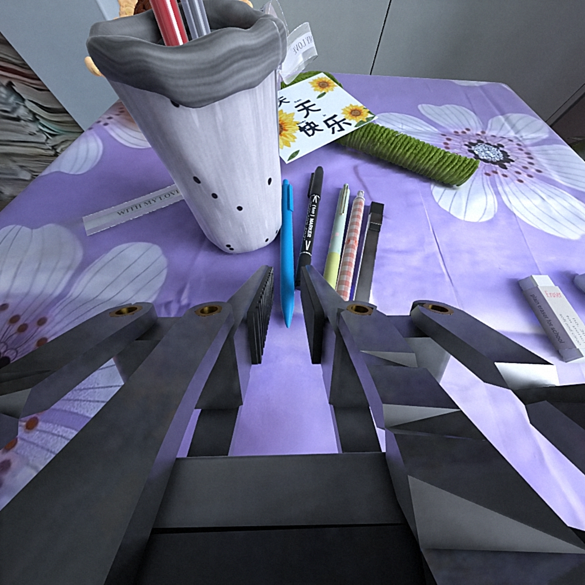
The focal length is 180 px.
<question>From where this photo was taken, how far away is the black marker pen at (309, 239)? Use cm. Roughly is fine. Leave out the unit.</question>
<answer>14</answer>
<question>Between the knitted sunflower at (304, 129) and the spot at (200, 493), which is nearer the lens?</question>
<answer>spot at (200, 493)</answer>
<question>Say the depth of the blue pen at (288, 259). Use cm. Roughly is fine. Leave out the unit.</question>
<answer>13</answer>
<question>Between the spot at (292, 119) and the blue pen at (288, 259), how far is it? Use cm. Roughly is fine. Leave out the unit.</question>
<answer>16</answer>
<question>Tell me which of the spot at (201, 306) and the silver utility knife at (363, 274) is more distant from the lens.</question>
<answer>silver utility knife at (363, 274)</answer>
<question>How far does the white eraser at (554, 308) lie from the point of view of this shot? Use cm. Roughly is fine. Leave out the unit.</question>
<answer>12</answer>
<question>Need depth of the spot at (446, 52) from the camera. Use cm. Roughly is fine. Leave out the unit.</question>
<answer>40</answer>
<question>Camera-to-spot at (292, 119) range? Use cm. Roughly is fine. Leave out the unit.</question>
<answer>18</answer>
